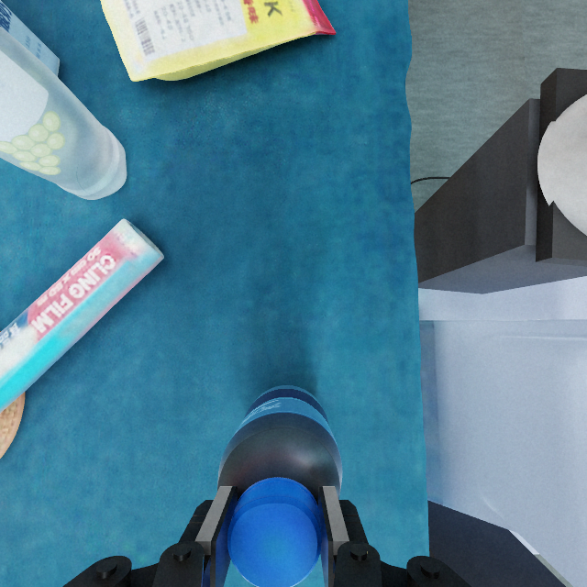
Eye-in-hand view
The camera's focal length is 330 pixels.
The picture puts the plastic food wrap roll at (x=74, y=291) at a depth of 25.7cm.
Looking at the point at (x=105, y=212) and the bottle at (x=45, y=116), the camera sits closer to the bottle at (x=45, y=116).
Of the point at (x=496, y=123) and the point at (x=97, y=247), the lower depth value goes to the point at (x=97, y=247).
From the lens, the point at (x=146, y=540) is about 27.7cm away.
